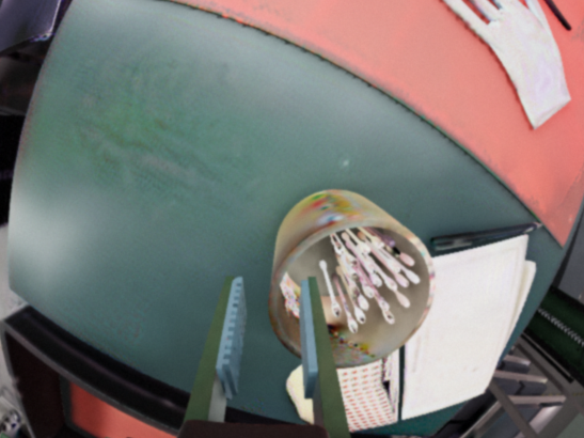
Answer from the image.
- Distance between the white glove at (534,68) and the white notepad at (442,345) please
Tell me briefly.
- Looks like 10.5in.
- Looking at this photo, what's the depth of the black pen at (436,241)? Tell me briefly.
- 7.6in.
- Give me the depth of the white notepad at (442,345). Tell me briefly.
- It's roughly 8.6in from the lens.
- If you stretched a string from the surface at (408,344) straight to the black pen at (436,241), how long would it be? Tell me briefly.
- They're about 3.7in apart.
